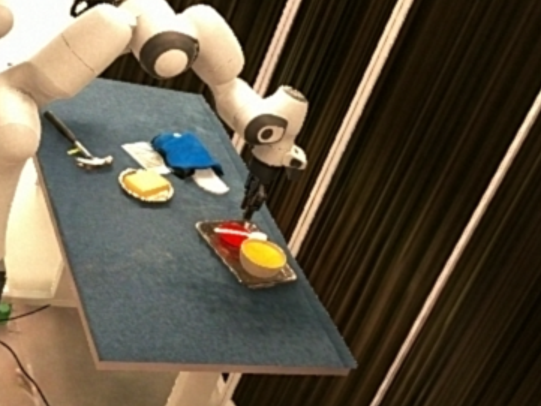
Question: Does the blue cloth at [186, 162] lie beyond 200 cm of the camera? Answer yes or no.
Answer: yes

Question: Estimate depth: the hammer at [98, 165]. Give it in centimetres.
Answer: 271 cm

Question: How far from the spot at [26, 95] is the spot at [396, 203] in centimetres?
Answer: 98 cm

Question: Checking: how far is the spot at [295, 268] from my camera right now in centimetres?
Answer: 267 cm

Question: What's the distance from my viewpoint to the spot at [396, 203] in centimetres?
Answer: 261 cm

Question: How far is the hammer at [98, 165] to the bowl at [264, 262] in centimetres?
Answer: 51 cm

